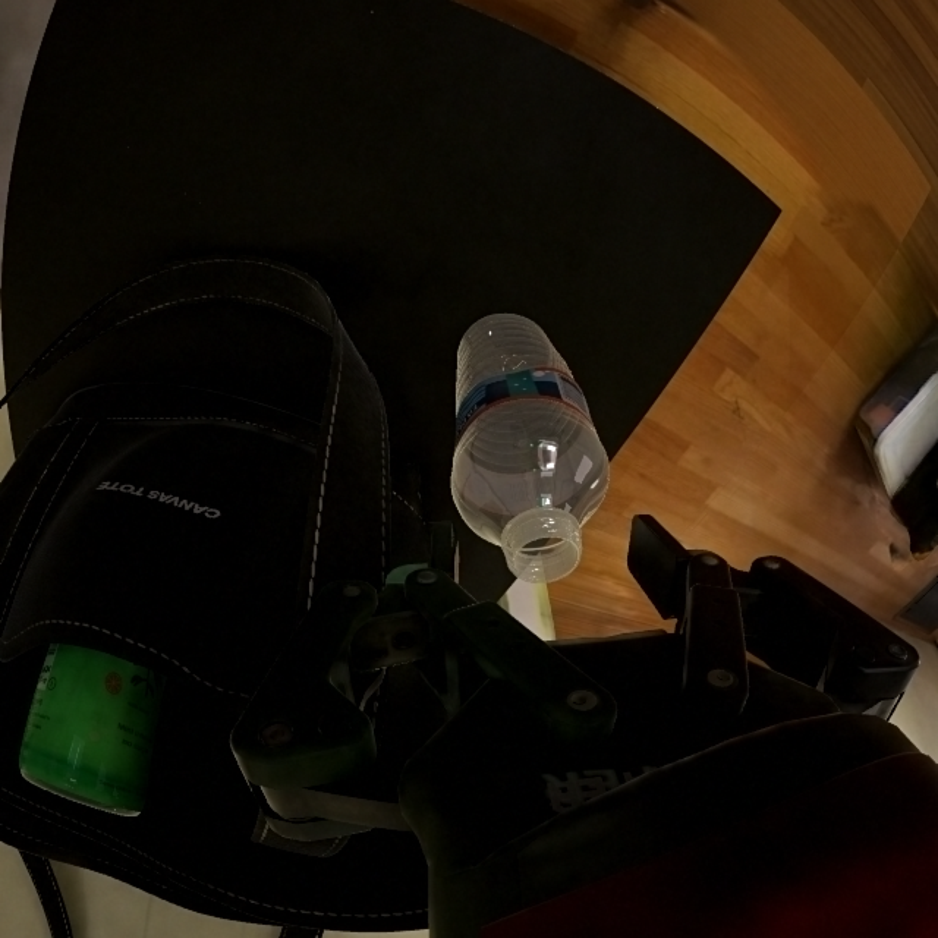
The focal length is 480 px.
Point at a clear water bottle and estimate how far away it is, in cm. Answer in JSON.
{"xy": [522, 453], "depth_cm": 17.3}
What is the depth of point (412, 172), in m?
0.248
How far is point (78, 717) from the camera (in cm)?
13.7
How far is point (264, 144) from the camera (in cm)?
22.9
